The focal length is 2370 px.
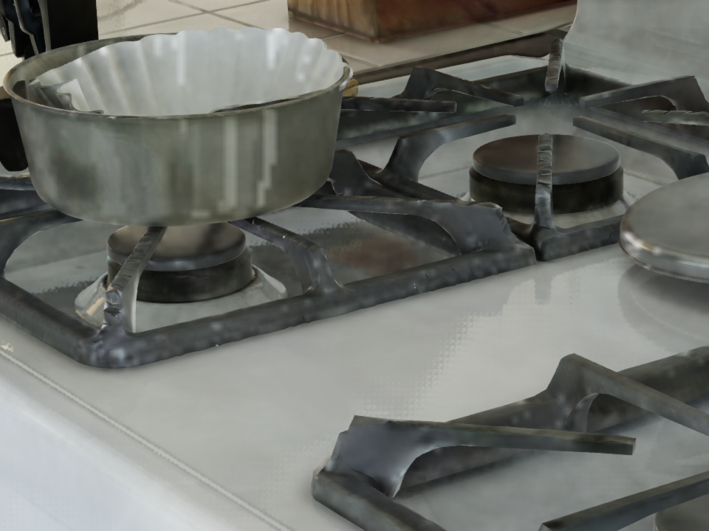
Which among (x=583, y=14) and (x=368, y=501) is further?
(x=583, y=14)

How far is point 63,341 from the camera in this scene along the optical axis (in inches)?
39.89

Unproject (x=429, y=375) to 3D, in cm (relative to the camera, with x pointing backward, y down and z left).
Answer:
(-98.0, 4.5, -3.1)

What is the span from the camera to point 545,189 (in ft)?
3.699

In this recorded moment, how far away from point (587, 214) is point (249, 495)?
0.425m

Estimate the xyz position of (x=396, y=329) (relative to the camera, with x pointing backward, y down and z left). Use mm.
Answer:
(-1032, 28, -18)

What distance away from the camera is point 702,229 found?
1.064 m

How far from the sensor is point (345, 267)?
1.204 meters

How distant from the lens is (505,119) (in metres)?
1.249

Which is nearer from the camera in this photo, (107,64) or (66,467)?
(66,467)

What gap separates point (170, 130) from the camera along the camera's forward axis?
105.4cm

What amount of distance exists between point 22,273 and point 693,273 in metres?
0.361

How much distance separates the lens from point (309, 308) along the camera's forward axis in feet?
3.419

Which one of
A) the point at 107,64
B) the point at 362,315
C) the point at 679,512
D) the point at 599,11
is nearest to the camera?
the point at 679,512

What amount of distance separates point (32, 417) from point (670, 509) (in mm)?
259

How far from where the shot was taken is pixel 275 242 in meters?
1.076

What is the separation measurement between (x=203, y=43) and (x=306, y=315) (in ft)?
0.694
